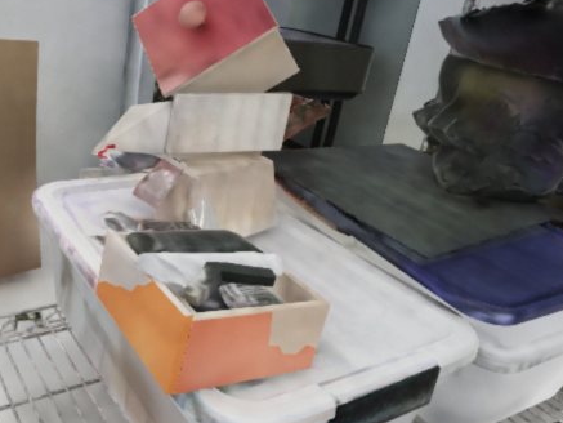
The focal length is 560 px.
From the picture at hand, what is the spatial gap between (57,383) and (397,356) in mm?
524

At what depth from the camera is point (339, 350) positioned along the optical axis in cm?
48.1

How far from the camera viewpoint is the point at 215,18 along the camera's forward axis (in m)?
0.514

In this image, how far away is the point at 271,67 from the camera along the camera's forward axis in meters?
0.561

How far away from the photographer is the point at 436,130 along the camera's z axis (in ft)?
2.461

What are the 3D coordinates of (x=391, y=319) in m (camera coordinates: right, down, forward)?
(0.100, 0.100, 0.546)

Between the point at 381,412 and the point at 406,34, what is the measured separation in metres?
0.987

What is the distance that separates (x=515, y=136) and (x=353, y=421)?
443 mm

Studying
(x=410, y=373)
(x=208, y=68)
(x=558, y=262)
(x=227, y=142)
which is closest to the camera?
(x=410, y=373)

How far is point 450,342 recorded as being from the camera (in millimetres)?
510

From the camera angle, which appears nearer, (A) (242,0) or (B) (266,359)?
(B) (266,359)

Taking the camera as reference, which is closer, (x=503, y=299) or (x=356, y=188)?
(x=503, y=299)

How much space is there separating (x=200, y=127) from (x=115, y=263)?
6.96 inches

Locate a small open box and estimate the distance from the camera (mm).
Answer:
(231, 325), 373 mm

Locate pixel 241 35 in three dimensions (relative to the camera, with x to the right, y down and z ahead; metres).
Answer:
(-0.037, -0.160, 0.501)

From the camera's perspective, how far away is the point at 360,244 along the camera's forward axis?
1028mm

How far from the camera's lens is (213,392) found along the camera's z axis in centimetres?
38.2

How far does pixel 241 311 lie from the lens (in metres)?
0.377
